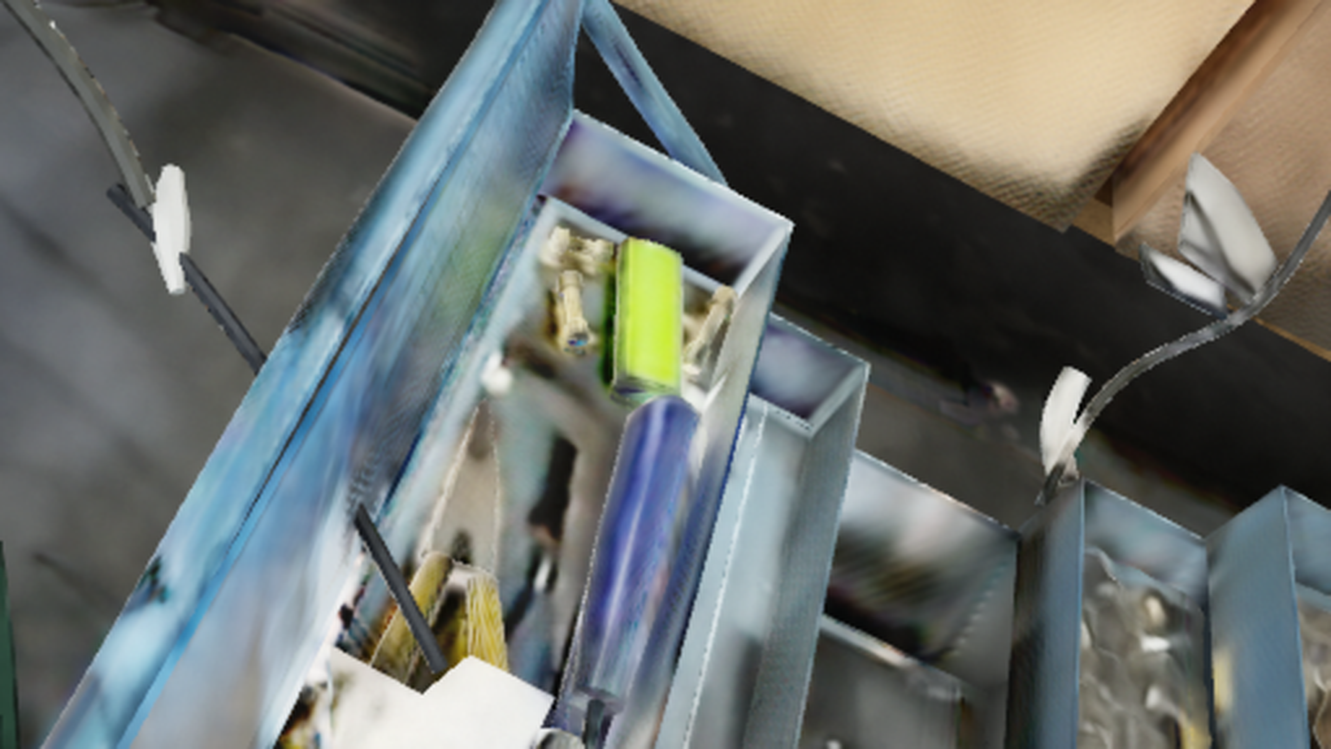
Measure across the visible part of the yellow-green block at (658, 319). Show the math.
Physical size ≈ 2.8 cm
Edge pixels: (616, 319), (683, 319)
Apparent size = 683 − 616 = 67 px
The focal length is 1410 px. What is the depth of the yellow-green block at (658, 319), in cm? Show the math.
Distance from the camera = focal length × physical size / apparent size = 1410 × 2.8 / 67 = 58.9 cm
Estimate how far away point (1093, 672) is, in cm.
61.9
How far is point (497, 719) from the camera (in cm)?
41.4
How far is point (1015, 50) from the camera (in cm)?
67.3
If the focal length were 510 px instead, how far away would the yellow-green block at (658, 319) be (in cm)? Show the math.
Distance from the camera = focal length × physical size / apparent size = 510 × 2.8 / 67 = 21.3 cm
